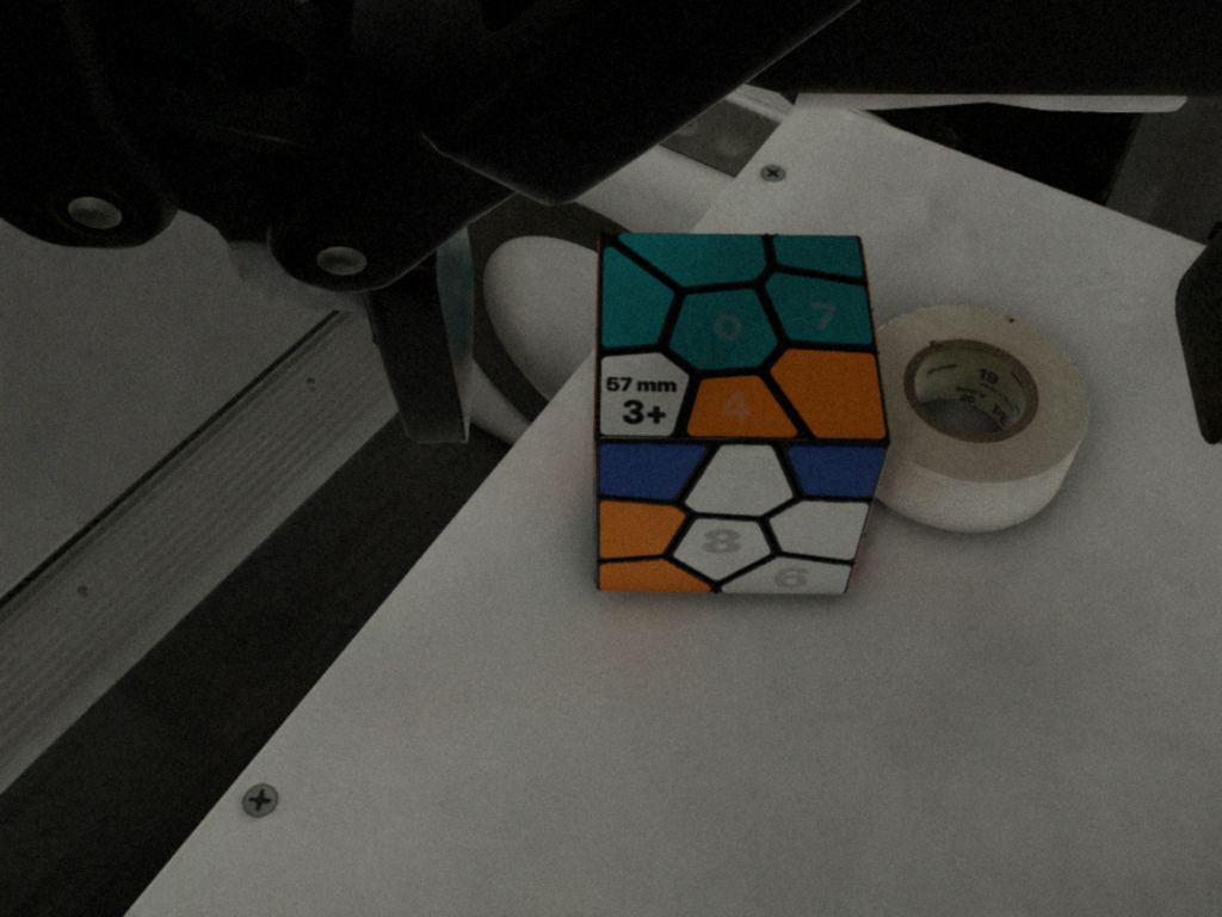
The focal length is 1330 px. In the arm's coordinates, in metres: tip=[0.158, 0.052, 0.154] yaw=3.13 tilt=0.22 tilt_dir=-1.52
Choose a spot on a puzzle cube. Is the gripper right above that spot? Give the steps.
Puzzle cube: at (763, 380)
Where the gripper would land: (733, 804)
Offset right in the picture ≈ 0.005 m
Offset up in the picture ≈ 0.065 m
Picture right, in the arm's axes = (cos(yaw), sin(yaw)) = (cos(3.13), sin(3.13)) = (-1.000, 0.012)
Picture up, in the arm's axes = (-sin(yaw), cos(yaw)) = (-0.012, -1.000)
Move = offset right × picture right + offset up × picture up = 0.005 × (-1.000, 0.012) + 0.065 × (-0.012, -1.000) = (-0.006, -0.065) m
New position = tip + move = (0.158, 0.052) + (-0.006, -0.065) = (0.152, -0.013) m
Distance to move = √((-0.006)² + (-0.065)²) = 0.065 m
Lined up (within 0.02 m)? 0.065 ≥ 0.02, so no
